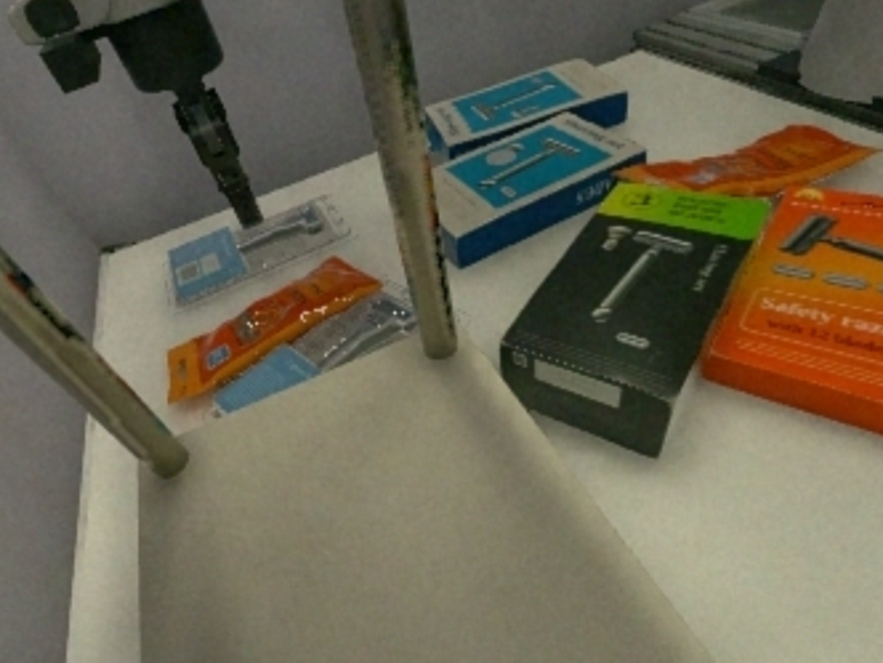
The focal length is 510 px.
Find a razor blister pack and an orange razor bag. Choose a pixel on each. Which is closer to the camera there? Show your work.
Razor blister pack: at (235, 267), depth ≈ 48.5 cm
Orange razor bag: at (309, 307), depth ≈ 39.9 cm
Depths: 39.9 < 48.5
Closer: orange razor bag
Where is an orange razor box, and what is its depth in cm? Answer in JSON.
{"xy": [873, 264], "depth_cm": 31.4}
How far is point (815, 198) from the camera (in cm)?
37.4
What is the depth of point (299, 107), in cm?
61.3
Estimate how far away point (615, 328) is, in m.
0.283
